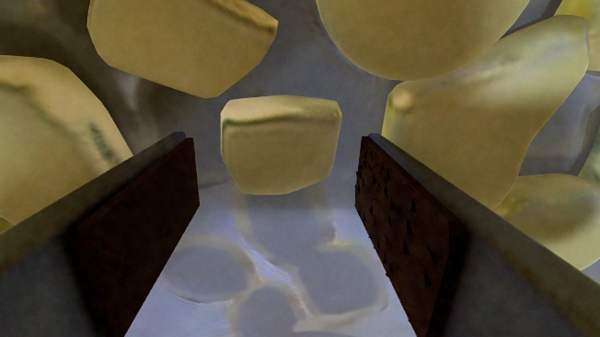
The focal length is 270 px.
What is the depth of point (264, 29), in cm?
6.7
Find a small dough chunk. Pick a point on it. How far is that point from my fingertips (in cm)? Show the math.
Where the fingertips would meet: at (276, 172), depth ≈ 8.8 cm
Small dough chunk: at (282, 140), depth ≈ 7.4 cm
Forward = object depth − fingertip depth = 7.4 − 8.8 = -1.4 cm
Right of the fingertips ≈ 0.2 cm
Down from the fingertips ≈ -1.0 cm
Distance = √(forward² + right² + down²) = √((-1.4)² + 0.2² + (-1.0)²) = 1.7 cm
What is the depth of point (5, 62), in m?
0.070
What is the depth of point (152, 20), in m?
0.061
